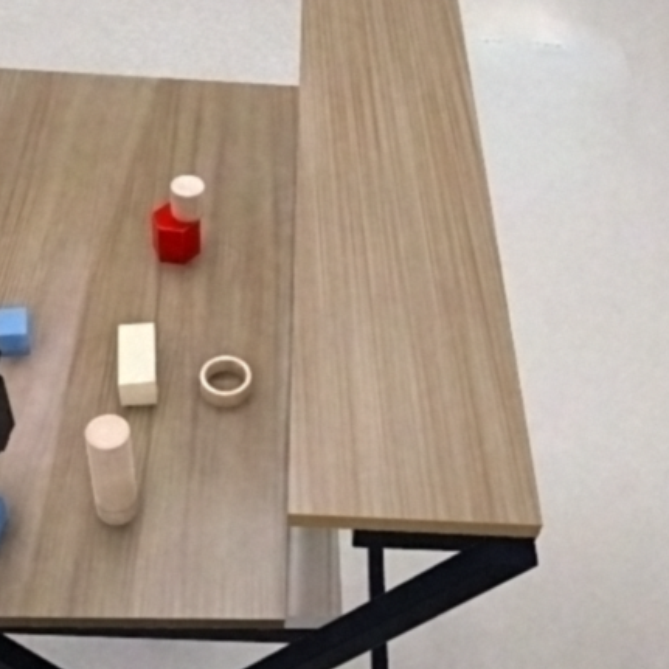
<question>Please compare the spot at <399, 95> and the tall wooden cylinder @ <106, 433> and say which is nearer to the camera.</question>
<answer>The tall wooden cylinder @ <106, 433></answer>
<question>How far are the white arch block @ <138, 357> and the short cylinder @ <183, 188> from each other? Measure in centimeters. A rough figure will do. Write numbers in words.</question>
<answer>Sixteen centimetres</answer>
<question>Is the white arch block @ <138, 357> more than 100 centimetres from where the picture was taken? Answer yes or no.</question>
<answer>No</answer>
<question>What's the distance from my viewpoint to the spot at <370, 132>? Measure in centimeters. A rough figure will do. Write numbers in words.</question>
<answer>Eighty-nine centimetres</answer>
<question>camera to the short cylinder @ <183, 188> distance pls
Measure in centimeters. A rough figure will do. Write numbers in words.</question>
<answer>Ninety-one centimetres</answer>
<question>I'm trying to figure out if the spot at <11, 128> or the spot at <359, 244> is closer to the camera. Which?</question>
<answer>The spot at <359, 244></answer>
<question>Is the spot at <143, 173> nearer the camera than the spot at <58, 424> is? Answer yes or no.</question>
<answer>No</answer>
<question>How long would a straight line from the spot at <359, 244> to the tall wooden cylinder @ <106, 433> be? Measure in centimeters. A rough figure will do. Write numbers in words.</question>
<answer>Twenty-three centimetres</answer>
